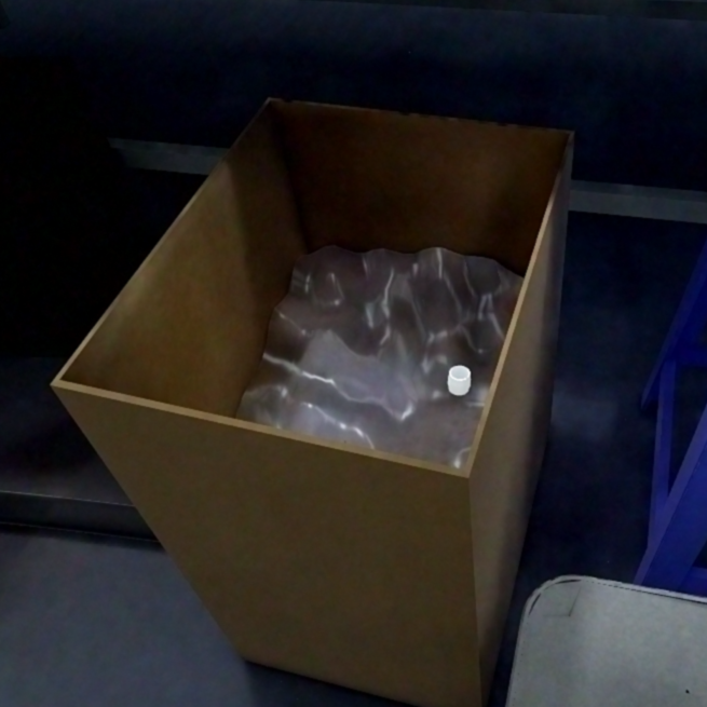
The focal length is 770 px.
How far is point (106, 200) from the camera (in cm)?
135.5
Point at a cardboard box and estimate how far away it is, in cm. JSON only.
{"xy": [330, 543], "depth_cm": 60.9}
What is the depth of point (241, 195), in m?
0.77
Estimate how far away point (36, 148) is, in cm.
115.6
